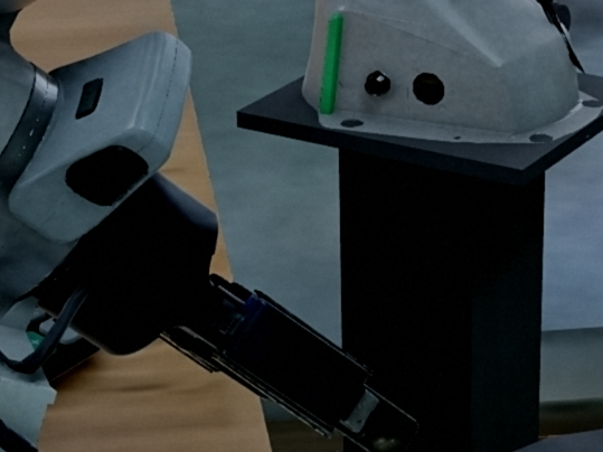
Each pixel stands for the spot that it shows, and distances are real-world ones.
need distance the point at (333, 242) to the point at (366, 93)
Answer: 3 feet.
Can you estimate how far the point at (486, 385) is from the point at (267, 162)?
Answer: 4 feet.
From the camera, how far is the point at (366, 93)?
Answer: 5 feet.
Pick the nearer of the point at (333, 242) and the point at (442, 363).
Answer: The point at (442, 363).
